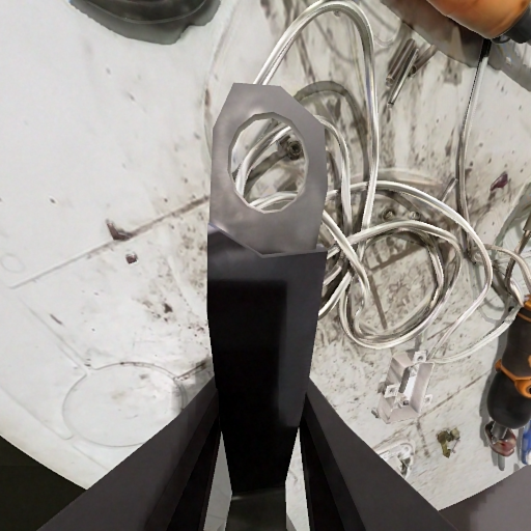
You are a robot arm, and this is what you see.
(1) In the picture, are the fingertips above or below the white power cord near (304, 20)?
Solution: Below.
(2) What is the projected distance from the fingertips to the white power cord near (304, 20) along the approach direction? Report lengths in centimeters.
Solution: 5.5 cm.
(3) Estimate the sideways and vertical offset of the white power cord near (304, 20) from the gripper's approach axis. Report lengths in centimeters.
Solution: 1.7 cm right, then 14.6 cm up.
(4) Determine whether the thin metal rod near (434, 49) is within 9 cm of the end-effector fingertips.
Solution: No.
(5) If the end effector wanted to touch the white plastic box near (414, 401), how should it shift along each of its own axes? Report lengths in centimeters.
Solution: 16.7 cm right, then 15.4 cm down, then 12.5 cm forward.
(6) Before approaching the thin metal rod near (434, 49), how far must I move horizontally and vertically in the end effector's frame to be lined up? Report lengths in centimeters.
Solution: 11.3 cm right, then 16.4 cm up.
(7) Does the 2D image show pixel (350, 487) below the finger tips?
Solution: Yes.
